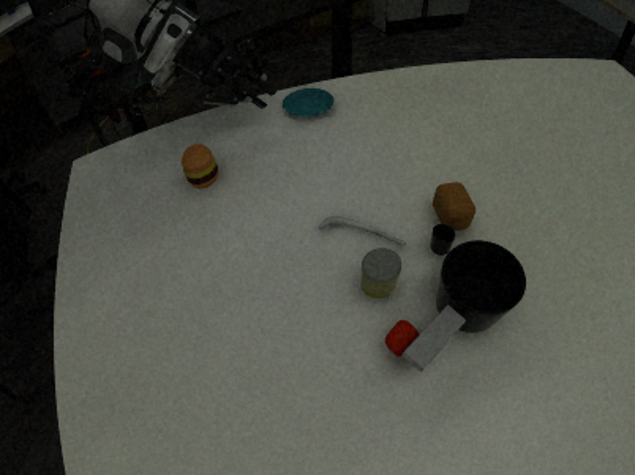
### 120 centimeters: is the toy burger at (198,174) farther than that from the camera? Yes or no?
no

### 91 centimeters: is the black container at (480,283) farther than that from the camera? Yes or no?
no

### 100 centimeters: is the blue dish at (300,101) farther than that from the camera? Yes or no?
no

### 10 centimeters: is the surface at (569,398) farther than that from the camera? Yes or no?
yes

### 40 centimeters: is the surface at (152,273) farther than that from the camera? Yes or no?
yes

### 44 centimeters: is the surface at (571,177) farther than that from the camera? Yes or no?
yes

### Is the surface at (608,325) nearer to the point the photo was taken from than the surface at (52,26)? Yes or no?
yes

